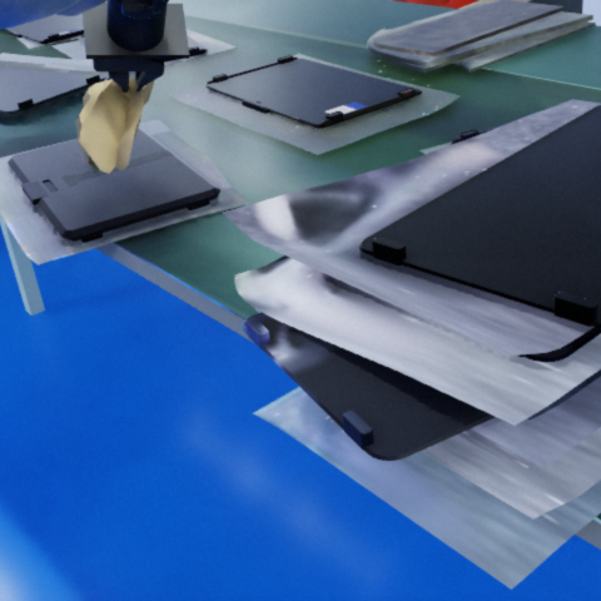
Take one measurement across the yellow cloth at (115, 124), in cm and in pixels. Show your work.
Physical size ≈ 6.1 cm
Edges: (80, 113), (137, 131)
Size in the image = √((137 - 80)² + (131 - 113)²) = 60 px
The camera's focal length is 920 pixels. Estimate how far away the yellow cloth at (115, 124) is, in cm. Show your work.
Distance from the camera = focal length · physical size / size in the image = 920 · 6.1 / 60 = 93.5 cm
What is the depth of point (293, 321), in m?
0.613
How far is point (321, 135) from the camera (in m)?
1.281
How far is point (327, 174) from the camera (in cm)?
116.1
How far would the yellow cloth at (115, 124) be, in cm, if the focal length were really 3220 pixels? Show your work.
Distance from the camera = focal length · physical size / size in the image = 3220 · 6.1 / 60 = 327.4 cm
